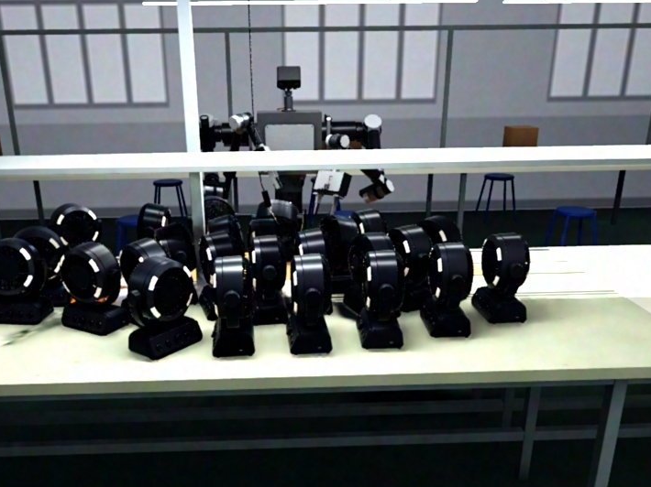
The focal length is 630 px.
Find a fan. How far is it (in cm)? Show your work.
Pixel: (165, 306)
Edge pixels: (162, 257), (166, 356)
Size in pixels = √((166 − 162)² + (356 − 257)²) = 99 px
True size ≈ 28.2 cm
Distance = focal length × true size ÷ size in pixels = 630 × 28.2 ÷ 99 = 179.5 cm
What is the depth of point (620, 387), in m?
1.76
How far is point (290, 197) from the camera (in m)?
3.26
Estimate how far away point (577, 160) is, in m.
1.95
